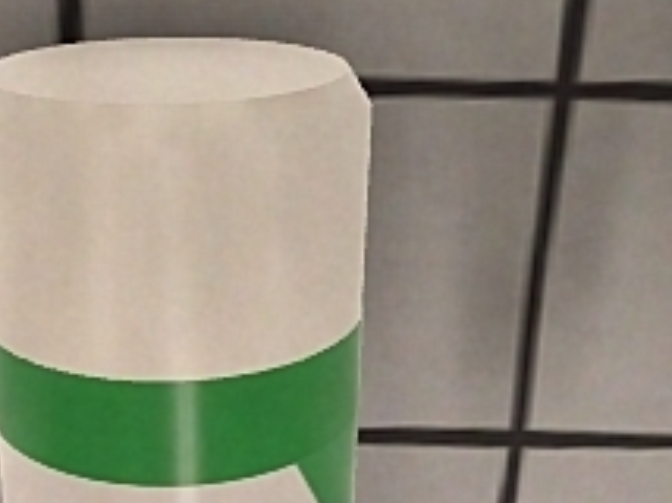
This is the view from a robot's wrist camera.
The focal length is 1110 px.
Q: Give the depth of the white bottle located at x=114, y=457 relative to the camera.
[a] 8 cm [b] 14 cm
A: a
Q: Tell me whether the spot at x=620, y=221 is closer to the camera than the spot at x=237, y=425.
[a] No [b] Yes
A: a
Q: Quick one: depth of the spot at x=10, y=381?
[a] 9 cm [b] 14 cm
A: a
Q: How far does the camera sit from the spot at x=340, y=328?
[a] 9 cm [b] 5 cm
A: a
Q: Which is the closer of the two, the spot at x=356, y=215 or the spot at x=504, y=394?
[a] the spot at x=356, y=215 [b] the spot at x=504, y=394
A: a
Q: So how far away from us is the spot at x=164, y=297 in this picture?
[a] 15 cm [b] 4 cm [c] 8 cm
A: c
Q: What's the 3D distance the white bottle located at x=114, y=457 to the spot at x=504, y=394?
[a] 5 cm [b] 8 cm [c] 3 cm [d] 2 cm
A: a
